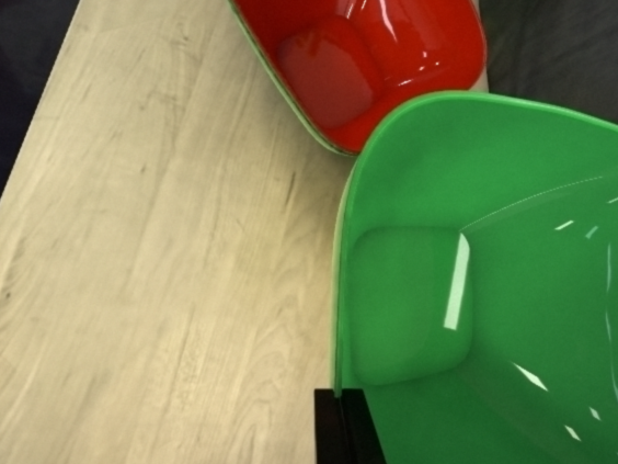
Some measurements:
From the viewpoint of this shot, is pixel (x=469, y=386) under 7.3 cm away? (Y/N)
N
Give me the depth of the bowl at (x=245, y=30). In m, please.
about 0.161 m
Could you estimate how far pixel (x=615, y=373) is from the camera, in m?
about 0.140 m
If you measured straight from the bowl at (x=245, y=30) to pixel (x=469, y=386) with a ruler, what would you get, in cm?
about 29.4 cm
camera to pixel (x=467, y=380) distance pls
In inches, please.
about 6.8 in
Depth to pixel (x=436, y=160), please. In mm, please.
about 113 mm
